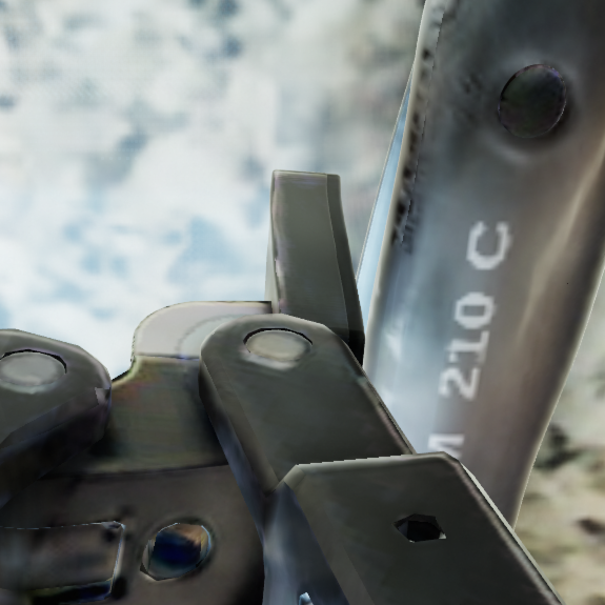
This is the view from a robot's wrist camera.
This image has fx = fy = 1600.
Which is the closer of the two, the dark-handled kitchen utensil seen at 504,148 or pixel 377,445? Pixel 377,445
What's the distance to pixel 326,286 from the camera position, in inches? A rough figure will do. Approx. 5 inches
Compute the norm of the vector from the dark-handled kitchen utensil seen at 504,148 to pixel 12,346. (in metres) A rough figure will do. Approx. 0.06 metres
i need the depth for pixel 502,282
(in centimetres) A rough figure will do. Approx. 16 centimetres
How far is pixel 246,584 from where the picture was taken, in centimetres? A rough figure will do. Approx. 12 centimetres
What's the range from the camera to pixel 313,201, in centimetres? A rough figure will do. Approx. 15 centimetres
